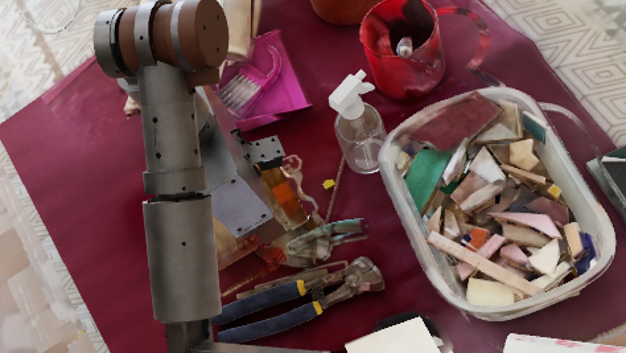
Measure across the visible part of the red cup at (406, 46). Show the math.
True size ≈ 9.2 cm
Edges: (365, 54), (440, 41)
Apparent size = √((440 - 365)² + (54 - 41)²) = 76 px
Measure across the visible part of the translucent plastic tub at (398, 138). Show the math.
True size ≈ 19.9 cm
Edges: (412, 244), (574, 163)
Apparent size = √((574 - 412)² + (244 - 163)²) = 181 px
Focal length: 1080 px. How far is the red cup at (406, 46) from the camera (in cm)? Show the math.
Depth = focal length × true size / apparent size = 1080 × 9.2 / 76 = 130.7 cm
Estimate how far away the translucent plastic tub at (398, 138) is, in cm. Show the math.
Depth = focal length × true size / apparent size = 1080 × 19.9 / 181 = 118.7 cm
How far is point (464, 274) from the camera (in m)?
1.21
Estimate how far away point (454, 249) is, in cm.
121.9
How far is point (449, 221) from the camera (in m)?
1.25
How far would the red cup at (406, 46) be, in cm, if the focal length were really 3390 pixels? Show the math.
Depth = focal length × true size / apparent size = 3390 × 9.2 / 76 = 410.4 cm
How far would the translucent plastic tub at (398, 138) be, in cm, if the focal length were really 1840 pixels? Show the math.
Depth = focal length × true size / apparent size = 1840 × 19.9 / 181 = 202.3 cm
